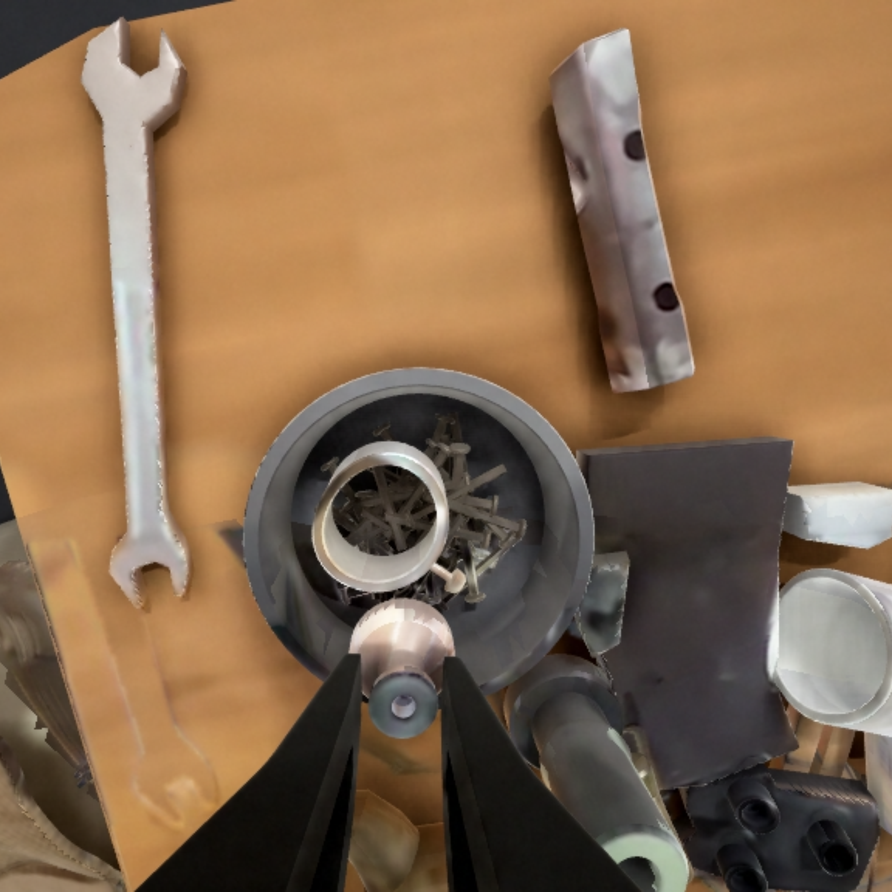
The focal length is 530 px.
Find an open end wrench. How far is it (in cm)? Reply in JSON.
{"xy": [161, 536], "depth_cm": 13.6}
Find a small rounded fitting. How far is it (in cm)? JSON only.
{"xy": [404, 637], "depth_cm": 10.4}
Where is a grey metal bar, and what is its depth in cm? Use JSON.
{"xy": [632, 222], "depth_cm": 11.5}
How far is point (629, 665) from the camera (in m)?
0.136
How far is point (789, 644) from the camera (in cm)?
14.2
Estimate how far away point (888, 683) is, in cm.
11.1
